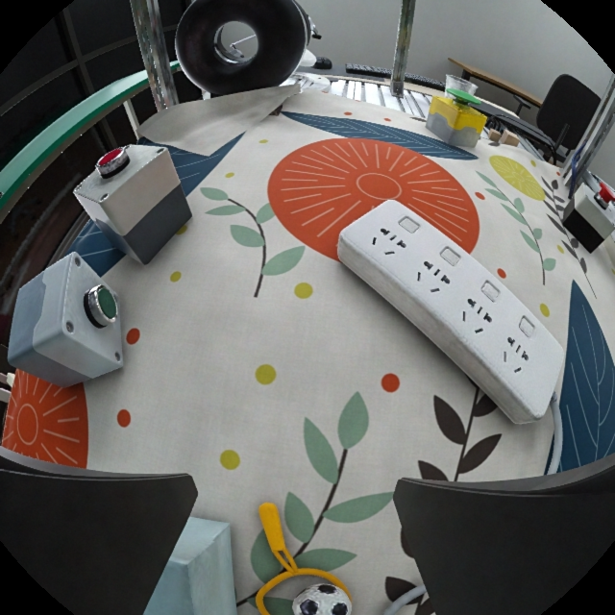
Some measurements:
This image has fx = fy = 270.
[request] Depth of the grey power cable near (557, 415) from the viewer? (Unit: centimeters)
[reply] 12.9 centimeters
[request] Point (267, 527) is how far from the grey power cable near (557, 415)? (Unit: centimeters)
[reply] 22.3 centimeters
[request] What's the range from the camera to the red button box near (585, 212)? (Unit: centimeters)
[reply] 21.4 centimeters
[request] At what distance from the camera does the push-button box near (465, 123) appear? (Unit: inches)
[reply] 11.5 inches
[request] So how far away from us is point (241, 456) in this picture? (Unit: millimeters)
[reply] 145 millimeters
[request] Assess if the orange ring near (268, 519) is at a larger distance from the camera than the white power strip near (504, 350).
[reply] no
